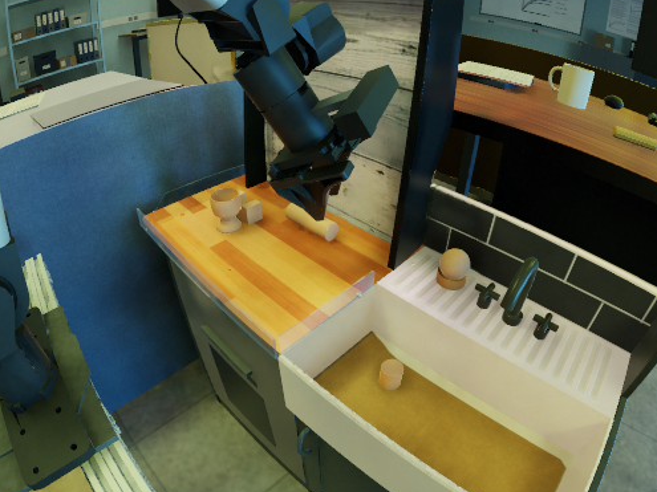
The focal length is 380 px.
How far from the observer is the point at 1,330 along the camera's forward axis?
195 millimetres

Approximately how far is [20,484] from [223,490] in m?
0.648

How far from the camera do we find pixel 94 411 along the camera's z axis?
0.253 meters

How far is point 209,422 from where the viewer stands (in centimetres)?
86.5

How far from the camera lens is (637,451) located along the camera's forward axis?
69.9 cm

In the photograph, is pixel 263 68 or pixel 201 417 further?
pixel 201 417

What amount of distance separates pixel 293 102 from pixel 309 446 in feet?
1.565

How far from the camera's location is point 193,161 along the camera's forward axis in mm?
730

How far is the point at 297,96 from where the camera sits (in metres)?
0.346

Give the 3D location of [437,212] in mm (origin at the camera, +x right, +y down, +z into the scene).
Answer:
(151, -46, 519)

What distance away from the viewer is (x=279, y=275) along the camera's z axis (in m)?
0.506

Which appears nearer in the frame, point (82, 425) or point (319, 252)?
point (82, 425)

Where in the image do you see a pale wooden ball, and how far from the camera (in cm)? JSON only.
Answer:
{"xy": [455, 257], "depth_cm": 46.3}

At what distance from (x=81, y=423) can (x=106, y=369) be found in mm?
688

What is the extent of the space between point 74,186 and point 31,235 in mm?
119

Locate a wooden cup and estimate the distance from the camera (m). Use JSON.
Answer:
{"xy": [227, 204], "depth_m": 0.552}

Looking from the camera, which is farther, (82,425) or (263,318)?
(263,318)

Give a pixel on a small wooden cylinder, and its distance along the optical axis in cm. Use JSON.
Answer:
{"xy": [386, 377], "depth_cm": 44.8}

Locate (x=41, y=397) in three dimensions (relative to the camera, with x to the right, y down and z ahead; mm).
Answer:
(-243, 126, 243)

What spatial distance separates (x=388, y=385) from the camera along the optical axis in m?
0.456
